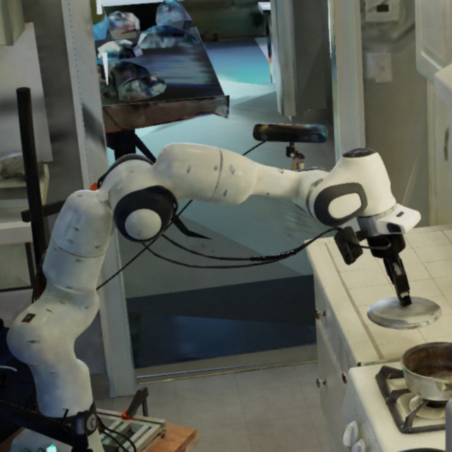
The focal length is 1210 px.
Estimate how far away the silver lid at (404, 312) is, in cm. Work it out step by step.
Physical size ≈ 15.8 cm
Edge pixels: (367, 314), (441, 311)
Size in pixels = sqrt((441 - 367)^2 + (314 - 311)^2) = 74 px
Distance from the camera = focal length * physical size / size in pixels = 1210 * 15.8 / 74 = 258.4 cm
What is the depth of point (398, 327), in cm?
253.7
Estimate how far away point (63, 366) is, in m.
2.419
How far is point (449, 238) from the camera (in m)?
3.331
